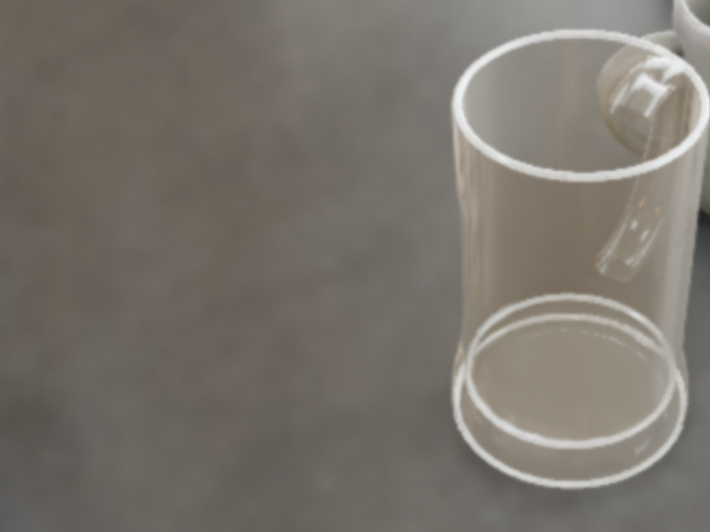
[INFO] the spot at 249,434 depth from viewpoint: 56cm
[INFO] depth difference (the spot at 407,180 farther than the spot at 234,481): 14cm
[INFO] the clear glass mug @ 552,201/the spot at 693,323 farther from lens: The spot at 693,323
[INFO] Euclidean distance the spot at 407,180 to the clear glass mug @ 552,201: 25cm
